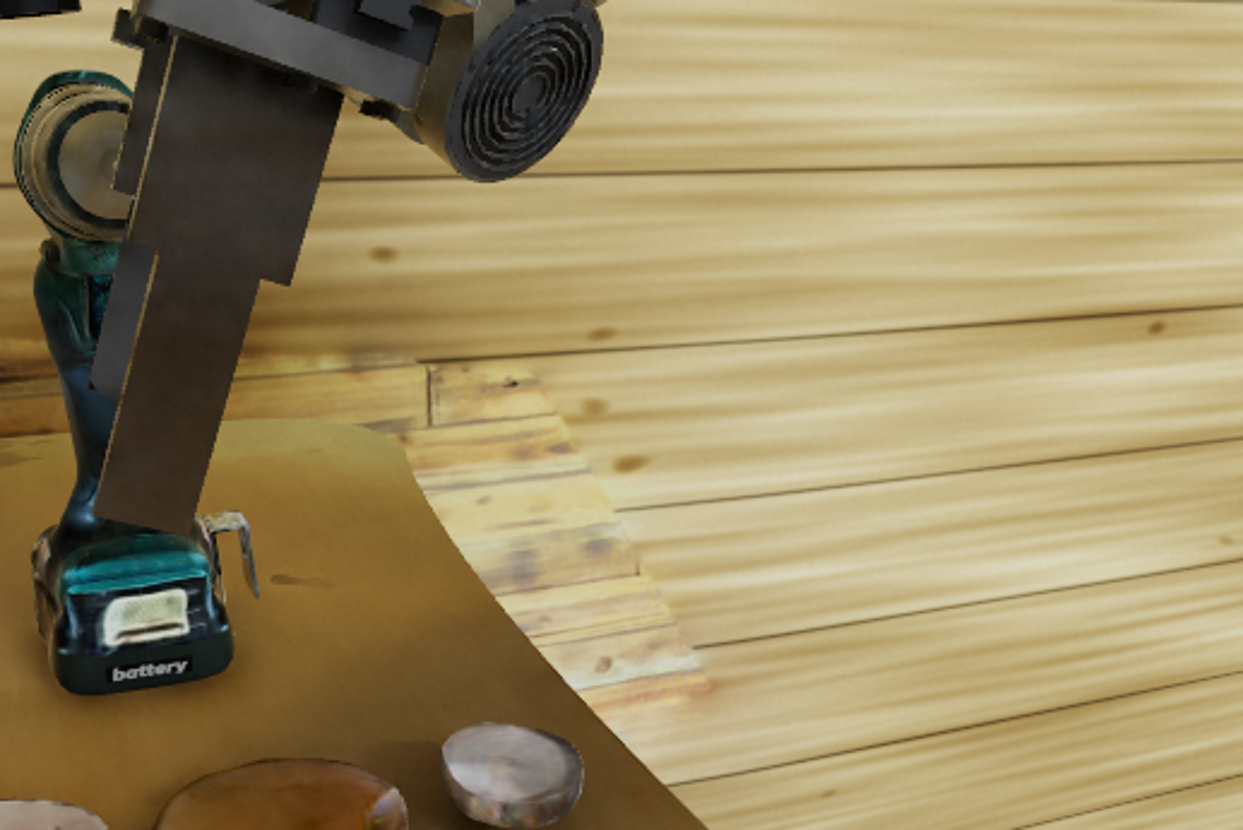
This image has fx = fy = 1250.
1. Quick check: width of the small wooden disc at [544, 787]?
I'd estimate 0.041 m.
